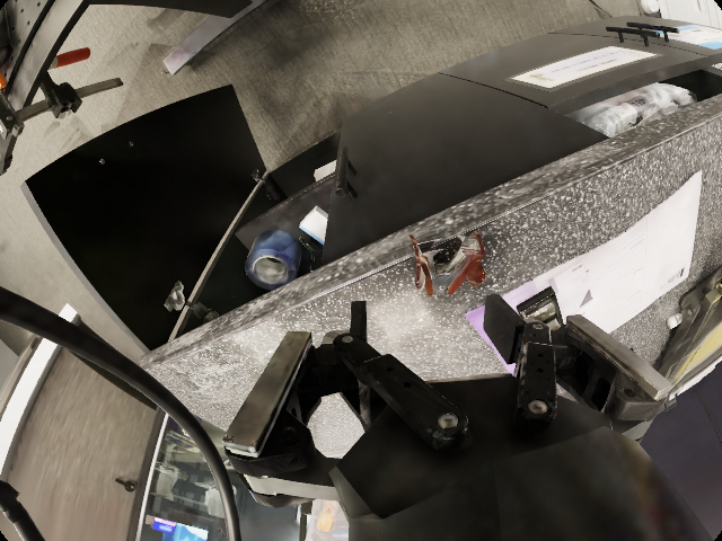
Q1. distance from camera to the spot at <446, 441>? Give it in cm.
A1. 6.3

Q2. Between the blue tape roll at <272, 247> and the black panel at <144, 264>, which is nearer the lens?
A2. black panel

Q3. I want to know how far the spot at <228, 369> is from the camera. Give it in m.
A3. 0.305

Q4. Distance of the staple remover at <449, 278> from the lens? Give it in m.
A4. 0.202

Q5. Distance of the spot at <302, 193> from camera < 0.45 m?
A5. nope

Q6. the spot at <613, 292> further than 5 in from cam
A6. yep

